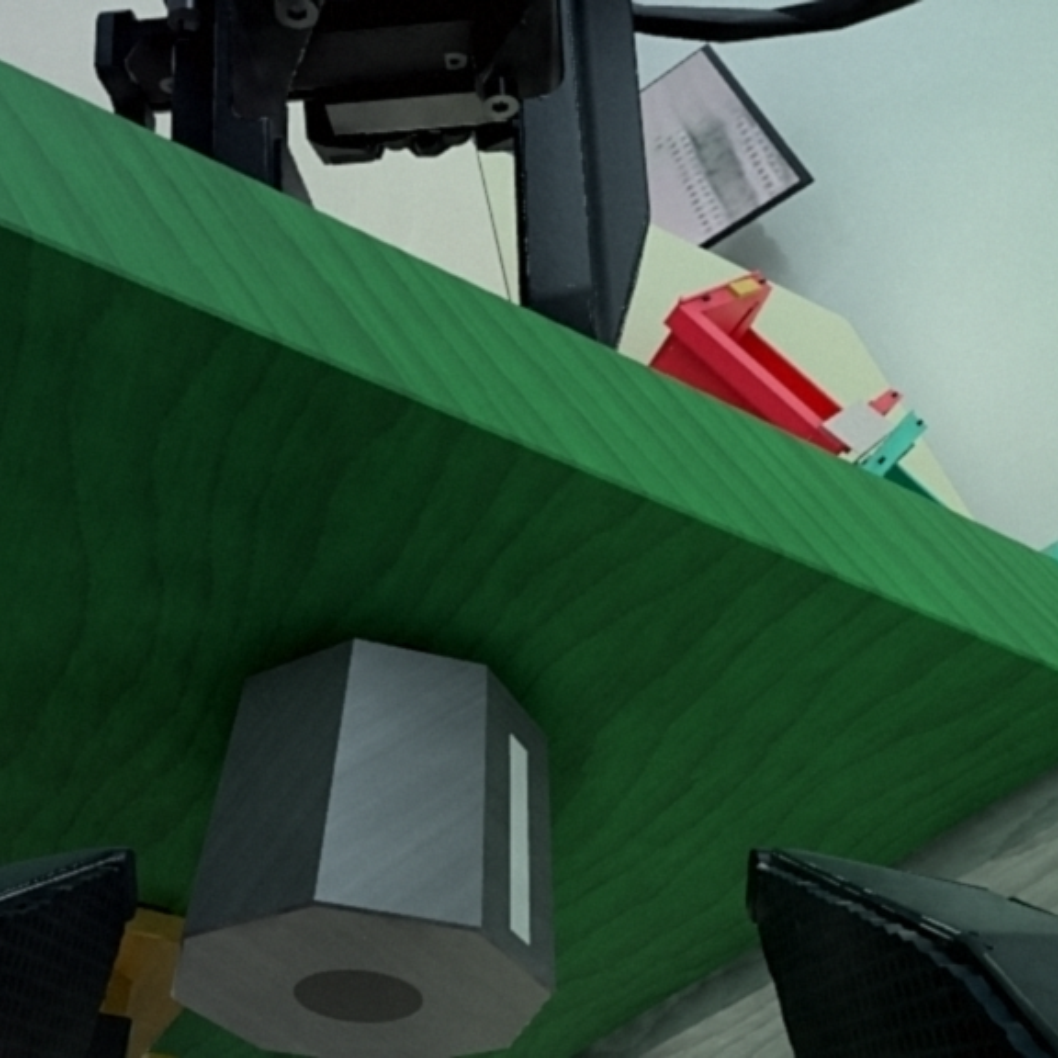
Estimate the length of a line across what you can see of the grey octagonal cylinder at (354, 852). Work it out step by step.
Physical size ≈ 2.8 cm
Edge pixels: (209, 824), (552, 892)
Apparent size = √((552 − 209)² + (892 − 824)²) = 350 px
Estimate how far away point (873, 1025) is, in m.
0.054
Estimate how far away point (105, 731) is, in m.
0.095
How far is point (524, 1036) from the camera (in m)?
0.150
